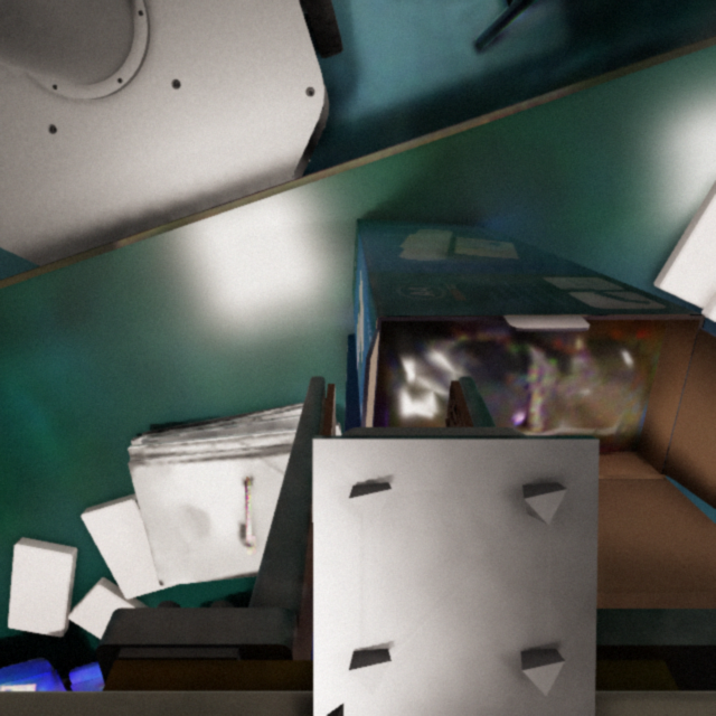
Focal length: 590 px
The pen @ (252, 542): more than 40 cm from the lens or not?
yes
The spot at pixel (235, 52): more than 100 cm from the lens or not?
no
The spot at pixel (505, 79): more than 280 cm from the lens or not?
no
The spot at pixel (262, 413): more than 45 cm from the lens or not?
yes
